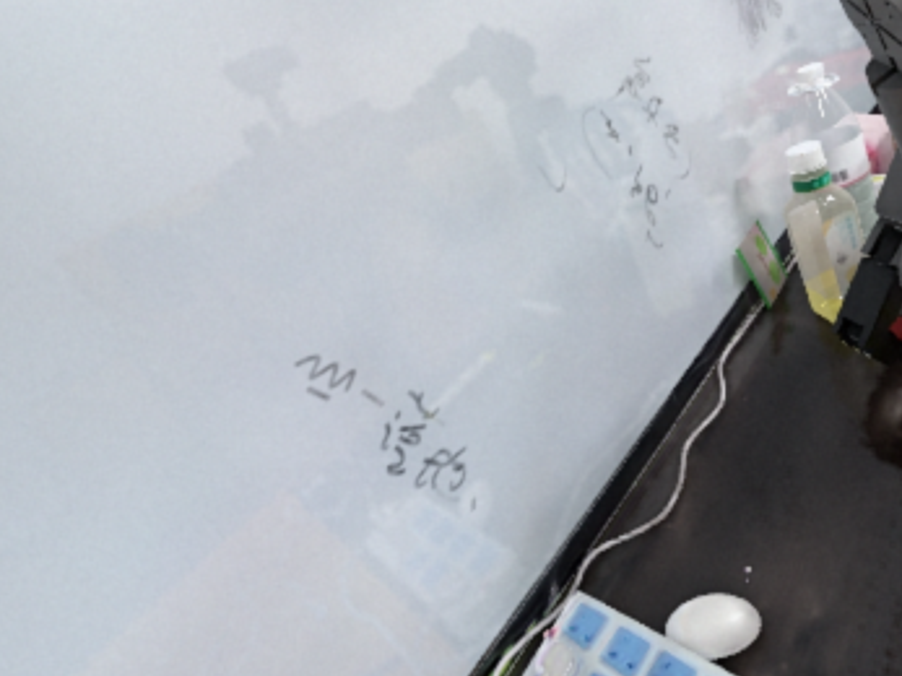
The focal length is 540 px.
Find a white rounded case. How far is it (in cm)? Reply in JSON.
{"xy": [718, 627], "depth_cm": 44.2}
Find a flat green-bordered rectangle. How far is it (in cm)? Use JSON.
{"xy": [757, 253], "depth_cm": 83.0}
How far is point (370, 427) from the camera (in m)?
0.441
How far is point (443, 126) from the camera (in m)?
0.489
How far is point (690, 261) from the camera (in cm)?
74.6
